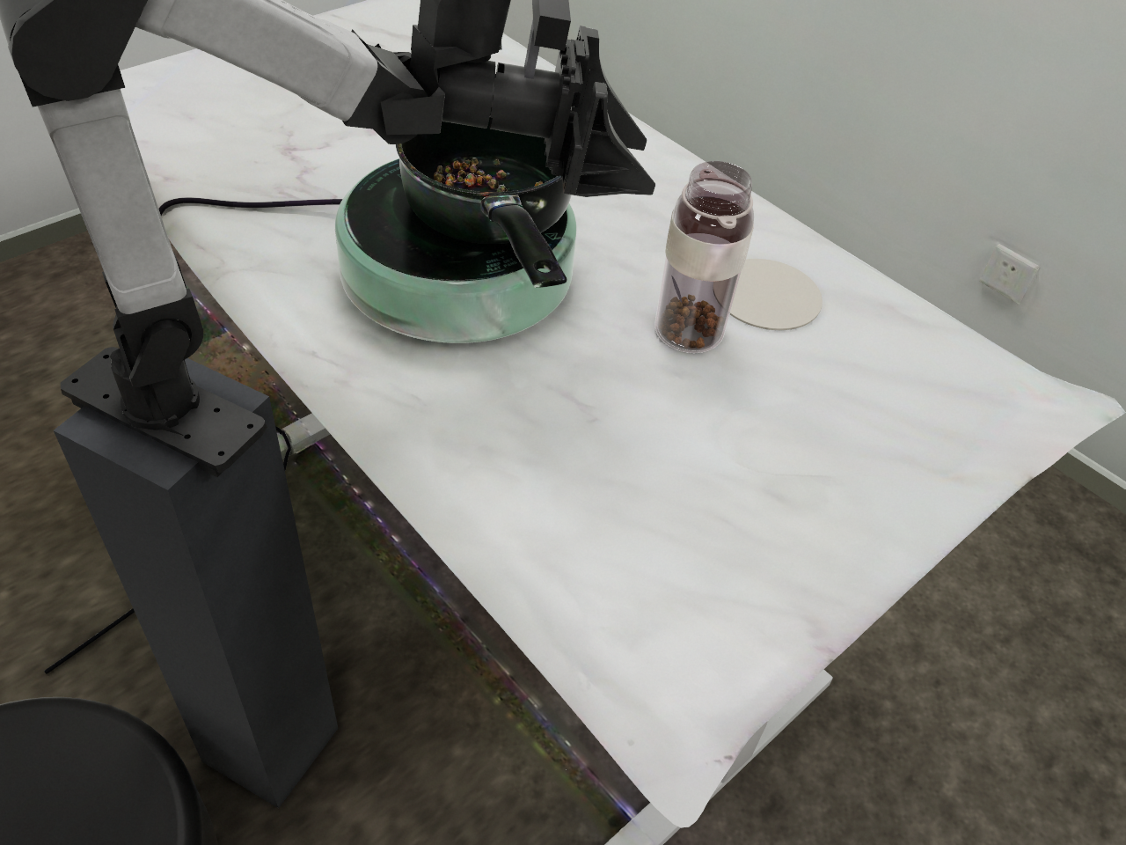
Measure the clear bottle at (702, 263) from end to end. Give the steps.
Physical size ≈ 20.1 cm
Edges: (682, 351), (726, 162)
Apparent size = √((726 - 682)² + (351 - 162)²) = 194 px
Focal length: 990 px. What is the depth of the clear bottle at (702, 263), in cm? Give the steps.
Depth = focal length · physical size / apparent size = 990 · 20.1 / 194 = 102.6 cm
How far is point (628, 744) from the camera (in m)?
0.768
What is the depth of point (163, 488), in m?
0.897
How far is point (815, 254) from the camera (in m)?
1.204
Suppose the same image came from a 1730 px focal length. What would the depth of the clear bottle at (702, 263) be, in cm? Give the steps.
Depth = focal length · physical size / apparent size = 1730 · 20.1 / 194 = 179.2 cm
